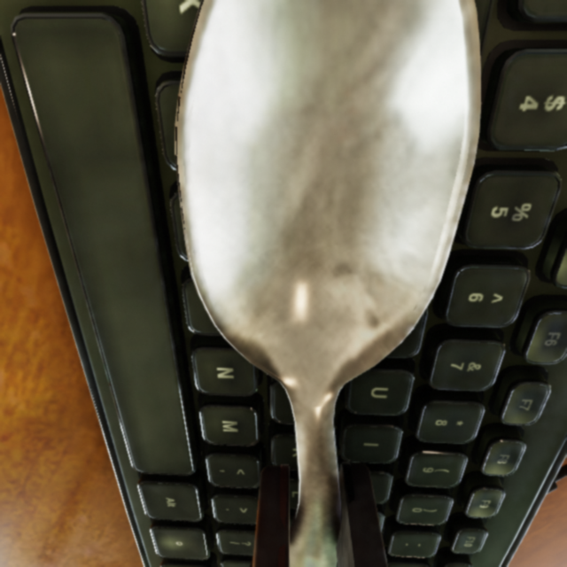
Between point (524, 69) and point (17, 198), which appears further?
point (17, 198)

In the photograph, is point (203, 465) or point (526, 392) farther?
point (203, 465)

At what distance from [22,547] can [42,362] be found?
110mm

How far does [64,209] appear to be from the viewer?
0.263 feet

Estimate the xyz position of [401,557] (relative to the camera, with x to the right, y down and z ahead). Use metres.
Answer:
(0.041, 0.095, 0.139)

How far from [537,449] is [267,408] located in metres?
0.077

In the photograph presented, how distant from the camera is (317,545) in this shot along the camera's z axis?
0.094 m

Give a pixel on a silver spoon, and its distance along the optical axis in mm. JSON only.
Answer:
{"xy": [359, 124], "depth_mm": 55}

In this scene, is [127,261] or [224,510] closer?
[127,261]

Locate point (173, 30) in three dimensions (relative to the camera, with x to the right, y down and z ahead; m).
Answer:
(-0.018, -0.041, 0.064)

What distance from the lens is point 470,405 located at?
10.0 centimetres

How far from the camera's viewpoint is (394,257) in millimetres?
65

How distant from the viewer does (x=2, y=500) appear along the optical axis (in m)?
0.158

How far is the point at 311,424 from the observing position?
77mm

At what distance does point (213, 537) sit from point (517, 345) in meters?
0.121

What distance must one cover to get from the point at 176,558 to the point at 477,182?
15.4cm

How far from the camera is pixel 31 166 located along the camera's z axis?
0.267 feet

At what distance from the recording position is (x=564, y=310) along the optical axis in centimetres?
8.6
